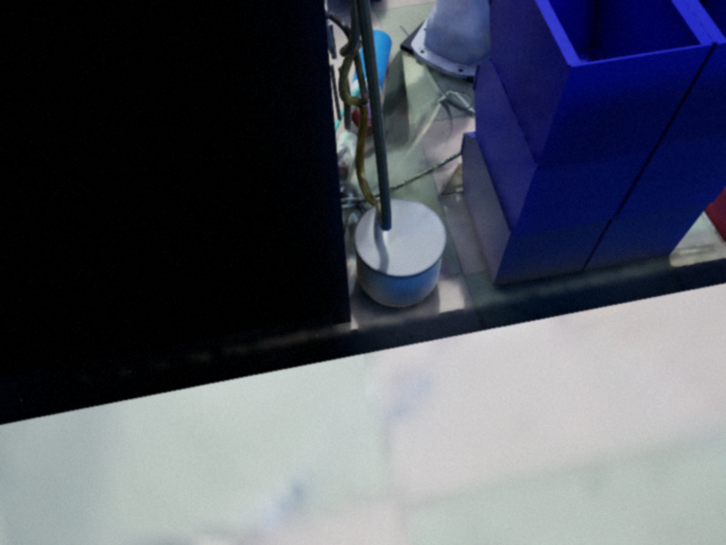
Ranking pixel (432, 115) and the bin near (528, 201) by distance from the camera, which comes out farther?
Pixel (432, 115)

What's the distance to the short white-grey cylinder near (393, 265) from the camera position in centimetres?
~79.4 centimeters

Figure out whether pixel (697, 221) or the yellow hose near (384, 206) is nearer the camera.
The yellow hose near (384, 206)

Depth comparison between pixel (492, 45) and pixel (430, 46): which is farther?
Pixel (430, 46)

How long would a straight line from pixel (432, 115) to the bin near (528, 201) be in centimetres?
~39.0 centimeters

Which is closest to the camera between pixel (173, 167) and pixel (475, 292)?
Pixel (173, 167)

